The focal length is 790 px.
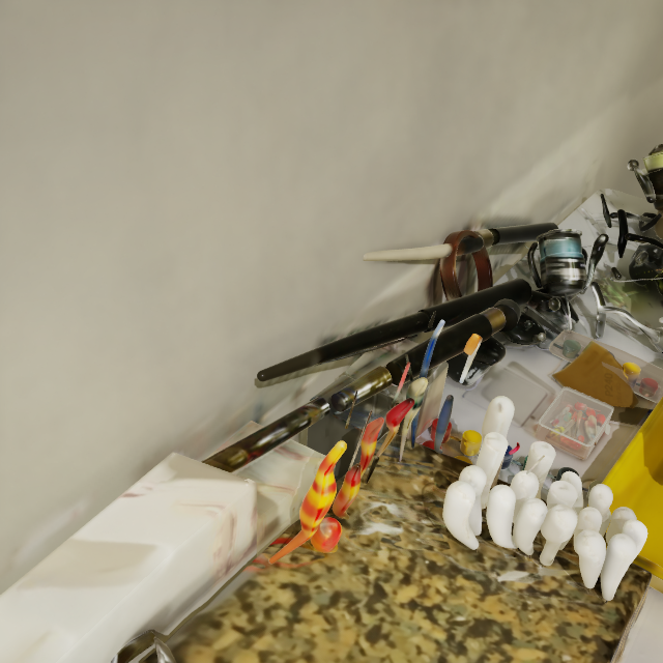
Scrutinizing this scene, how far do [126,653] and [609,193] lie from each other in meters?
0.993

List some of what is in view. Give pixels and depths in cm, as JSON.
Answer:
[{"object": "long fishing rod", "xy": [395, 327], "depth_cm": 72.2}, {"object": "white float", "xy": [458, 491], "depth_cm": 52.5}]

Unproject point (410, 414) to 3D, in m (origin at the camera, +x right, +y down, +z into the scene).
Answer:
(0.059, 0.063, 0.591)

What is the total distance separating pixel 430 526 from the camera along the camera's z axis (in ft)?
1.931

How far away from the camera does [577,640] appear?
51.5cm

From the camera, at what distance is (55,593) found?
46.0 centimetres

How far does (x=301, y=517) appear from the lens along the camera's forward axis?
1.673 feet

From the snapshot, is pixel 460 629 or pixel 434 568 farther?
pixel 434 568

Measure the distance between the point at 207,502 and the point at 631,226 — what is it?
2.699 ft

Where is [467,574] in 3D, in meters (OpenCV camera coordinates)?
(0.096, 0.171, 0.554)

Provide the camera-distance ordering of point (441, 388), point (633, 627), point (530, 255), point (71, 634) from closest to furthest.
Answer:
point (71, 634)
point (633, 627)
point (441, 388)
point (530, 255)

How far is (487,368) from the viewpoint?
2.493 feet

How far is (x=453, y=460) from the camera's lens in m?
0.649

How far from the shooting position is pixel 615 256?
1041 millimetres

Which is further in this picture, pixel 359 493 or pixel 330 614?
pixel 359 493

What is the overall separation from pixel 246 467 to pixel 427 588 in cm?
16.1

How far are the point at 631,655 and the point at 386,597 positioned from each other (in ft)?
0.612

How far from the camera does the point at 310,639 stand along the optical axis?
0.503 metres
